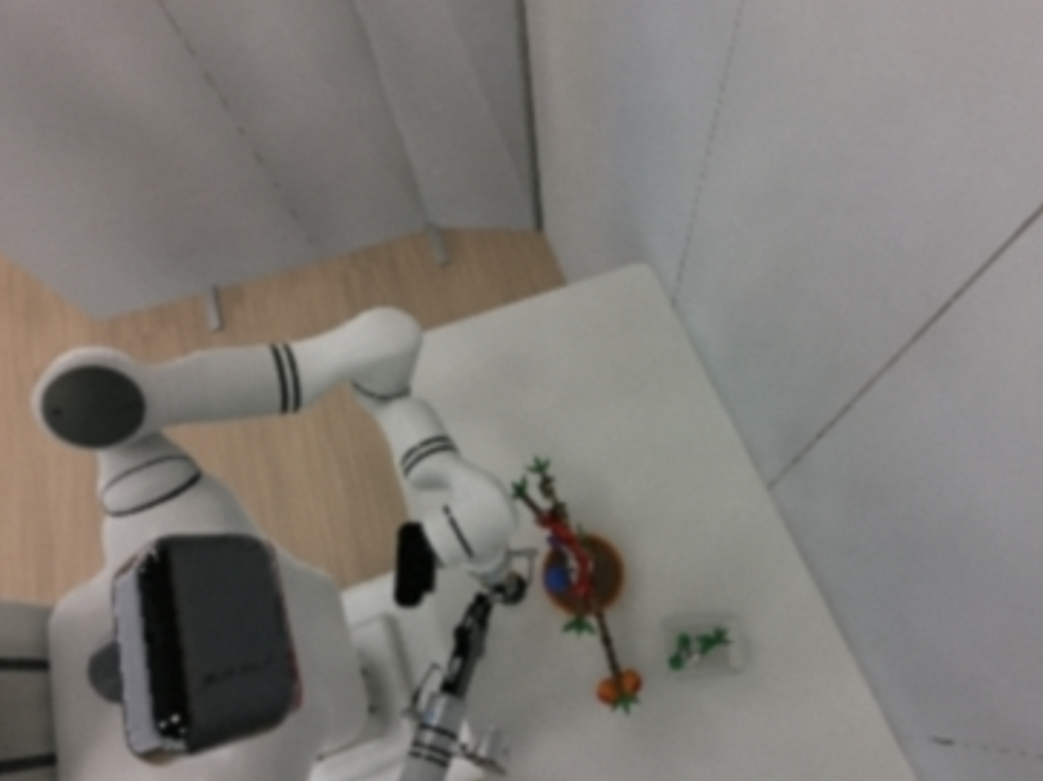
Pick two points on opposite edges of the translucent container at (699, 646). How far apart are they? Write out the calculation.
True size ≈ 12.4 cm
Opposite edges: (661, 646), (743, 646)
Size in the image = 743 − 661 = 82 px
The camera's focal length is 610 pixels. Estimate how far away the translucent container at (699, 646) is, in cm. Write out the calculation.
Depth = focal length × true size / size in the image = 610 × 12.4 / 82 = 92.2 cm
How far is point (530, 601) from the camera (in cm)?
99.5
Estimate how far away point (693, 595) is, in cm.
98.9
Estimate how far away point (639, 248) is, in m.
1.271
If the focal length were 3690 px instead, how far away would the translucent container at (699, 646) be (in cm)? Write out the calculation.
Depth = focal length × true size / size in the image = 3690 × 12.4 / 82 = 558.0 cm
